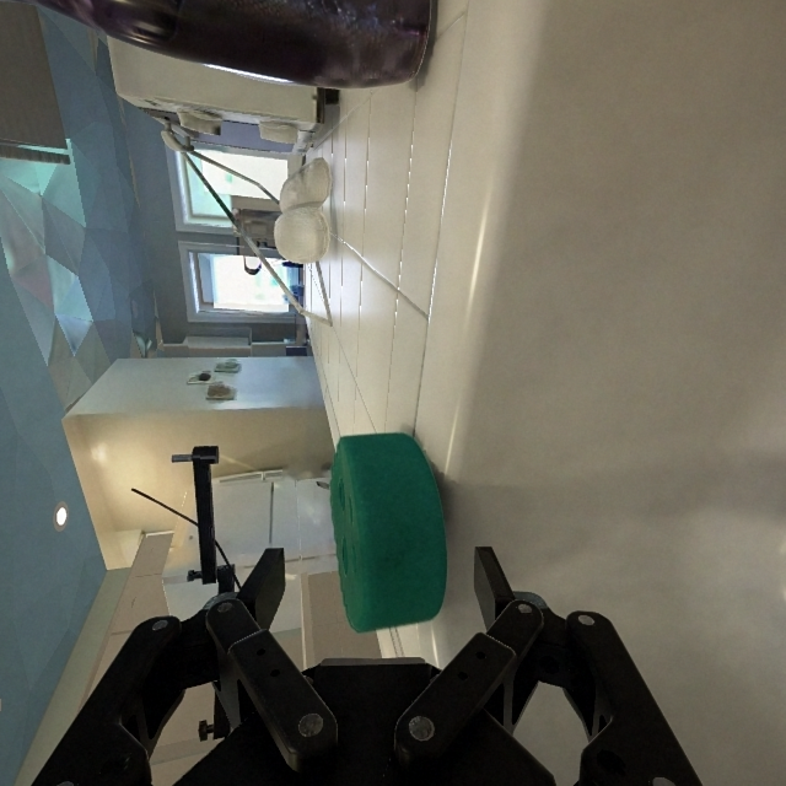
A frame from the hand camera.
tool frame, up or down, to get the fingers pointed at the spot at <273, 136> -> For pointing at the spot at <273, 136>, the required vertical shift in the gripper frame is up.
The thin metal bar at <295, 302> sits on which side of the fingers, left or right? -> The thin metal bar at <295, 302>? left.
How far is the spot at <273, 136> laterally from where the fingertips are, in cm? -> Should be 11.9 cm left.
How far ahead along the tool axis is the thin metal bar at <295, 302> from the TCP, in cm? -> 38.6 cm or so.
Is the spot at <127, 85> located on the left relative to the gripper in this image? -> Yep
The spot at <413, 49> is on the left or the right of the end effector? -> That's right.
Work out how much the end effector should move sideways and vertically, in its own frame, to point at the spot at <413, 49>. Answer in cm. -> Move the gripper 1.5 cm right and 22.0 cm up.
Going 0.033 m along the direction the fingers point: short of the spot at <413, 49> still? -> Nope
